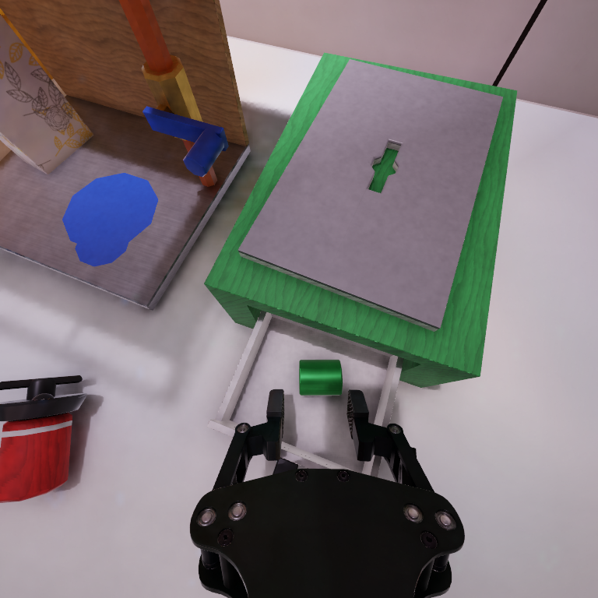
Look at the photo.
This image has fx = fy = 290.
Before I do anything, I need to know how wide the thin grey panel at 448,131 is. [centimeters] Answer in a sentence.
It measures about 11.0 cm.

Give me the width of the small green cylinder at 319,376, please. [centimeters] Tell me briefly.
Around 2.7 cm, I'd say.

So how far away from us is the red cylinder at 40,473 in this picture? [centimeters] Tell me briefly.
Estimated at 16.6 cm.

